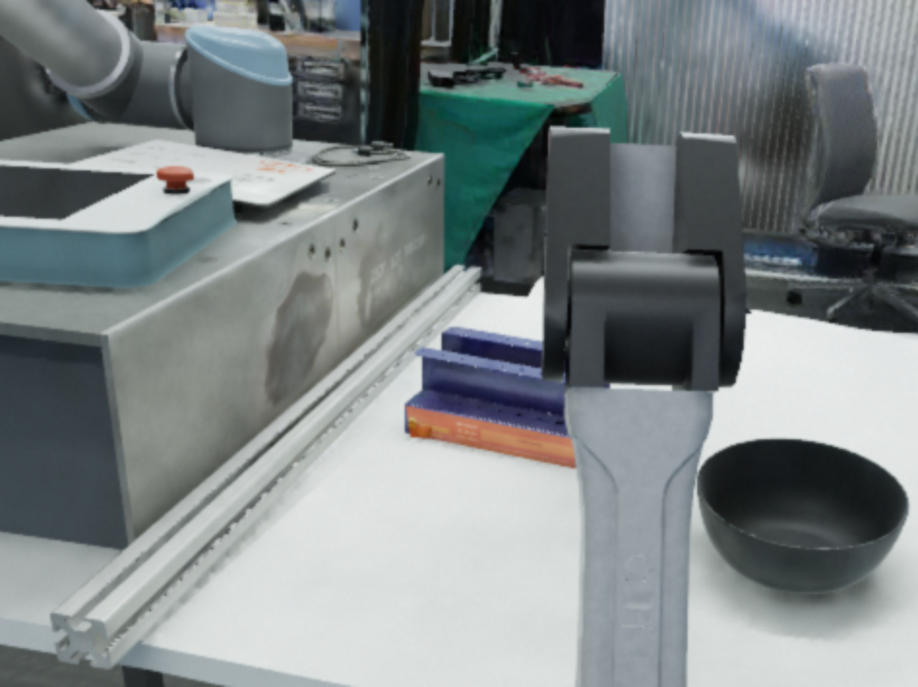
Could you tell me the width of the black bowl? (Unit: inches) 7
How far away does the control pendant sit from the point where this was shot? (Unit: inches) 31
